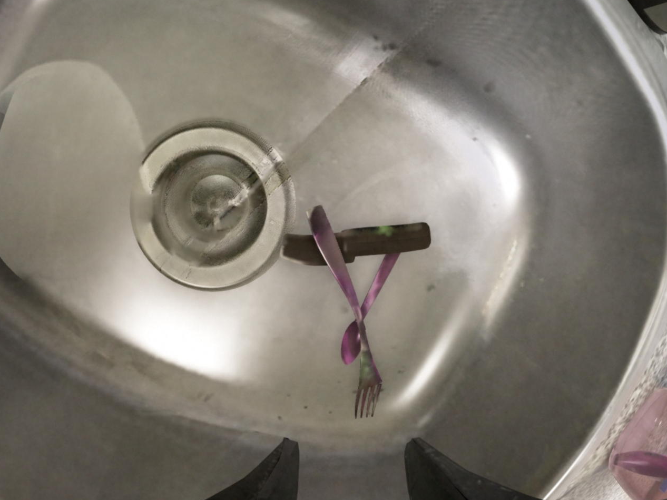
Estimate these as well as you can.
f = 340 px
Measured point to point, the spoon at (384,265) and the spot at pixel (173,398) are 203 millimetres apart.
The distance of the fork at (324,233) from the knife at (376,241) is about 39 millimetres.
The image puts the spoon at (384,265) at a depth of 260 millimetres.
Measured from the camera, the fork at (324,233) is 237 millimetres away.
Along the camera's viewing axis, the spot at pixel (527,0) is 122 millimetres out.
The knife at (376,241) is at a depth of 246 millimetres.
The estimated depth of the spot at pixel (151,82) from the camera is 203 millimetres.
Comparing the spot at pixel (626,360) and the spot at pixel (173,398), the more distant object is the spot at pixel (173,398).
